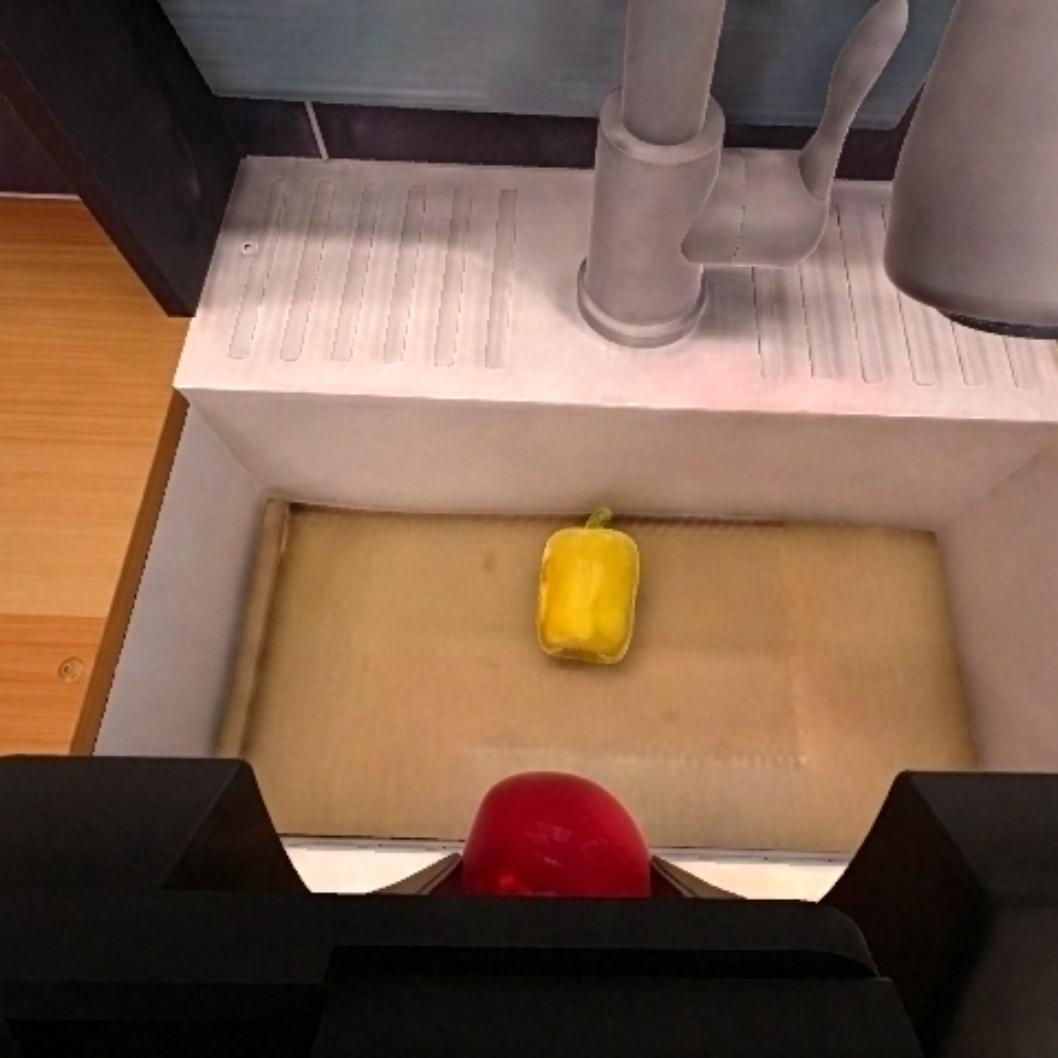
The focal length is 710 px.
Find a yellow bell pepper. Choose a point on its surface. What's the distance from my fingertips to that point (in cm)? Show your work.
Where the fingertips would meet: pixel (551, 872), depth ≈ 15.1 cm
Yellow bell pepper: pixel (589, 556), depth ≈ 28.6 cm
Ahead = object depth - fingertip depth = 28.6 - 15.1 = 13.5 cm
Right of the fingertips ≈ 1.3 cm
Down from the fingertips ≈ -6.2 cm
Total distance = √(ahead² + right² + down²) = √(13.5² + 1.3² + (-6.2)²) = 14.9 cm
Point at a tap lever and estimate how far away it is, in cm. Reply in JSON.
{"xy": [799, 214], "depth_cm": 21.7}
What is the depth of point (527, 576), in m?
0.332
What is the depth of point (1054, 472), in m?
0.266
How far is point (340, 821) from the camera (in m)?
0.292
